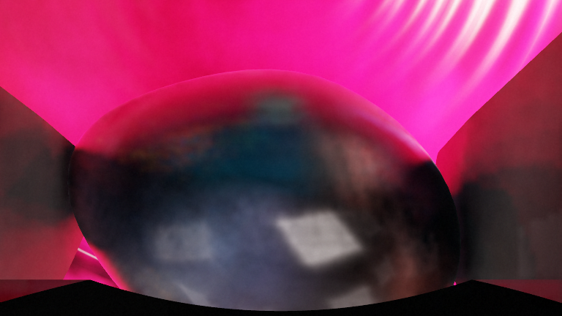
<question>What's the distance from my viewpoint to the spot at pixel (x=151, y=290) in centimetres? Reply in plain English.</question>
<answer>Looks like 8.4 centimetres.</answer>
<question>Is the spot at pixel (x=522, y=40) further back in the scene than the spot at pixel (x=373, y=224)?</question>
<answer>Yes</answer>
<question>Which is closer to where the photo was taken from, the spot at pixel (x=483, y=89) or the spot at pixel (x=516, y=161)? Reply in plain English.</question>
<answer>That's the spot at pixel (x=516, y=161).</answer>
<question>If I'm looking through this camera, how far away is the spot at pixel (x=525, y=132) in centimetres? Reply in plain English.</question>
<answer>I'd say 7.0 centimetres.</answer>
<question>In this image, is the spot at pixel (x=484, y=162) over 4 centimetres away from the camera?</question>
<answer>Yes</answer>
